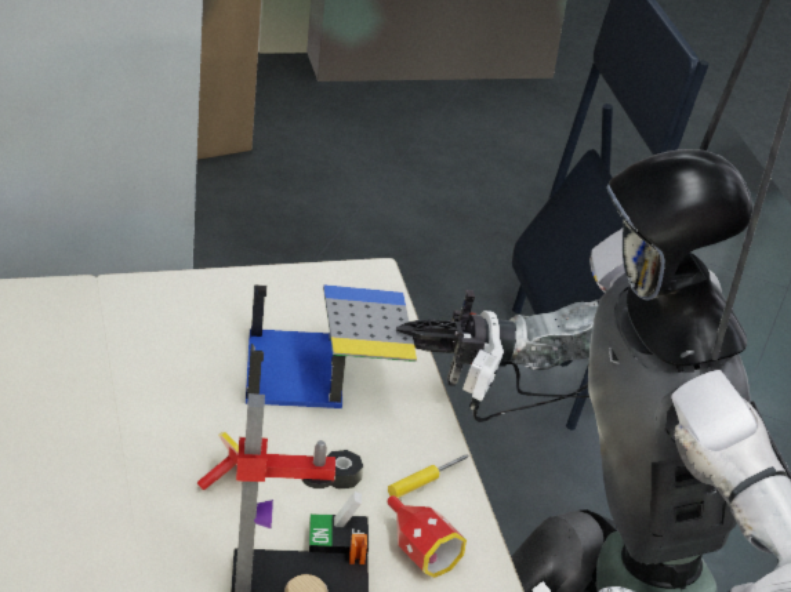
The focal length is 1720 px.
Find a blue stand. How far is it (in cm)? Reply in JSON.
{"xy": [311, 382], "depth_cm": 210.1}
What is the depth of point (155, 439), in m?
1.99
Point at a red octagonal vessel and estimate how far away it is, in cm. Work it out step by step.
Location: (441, 540)
Edges: (388, 498), (455, 565)
Size in pixels = √((455 - 388)² + (565 - 498)²) = 95 px
Real size ≈ 10.8 cm
Depth = focal length × real size / size in pixels = 1720 × 10.8 / 95 = 195.5 cm
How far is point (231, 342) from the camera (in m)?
2.16
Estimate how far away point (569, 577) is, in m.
2.08
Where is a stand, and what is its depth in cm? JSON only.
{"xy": [337, 549], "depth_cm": 186.2}
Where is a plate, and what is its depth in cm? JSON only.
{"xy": [372, 331], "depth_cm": 204.4}
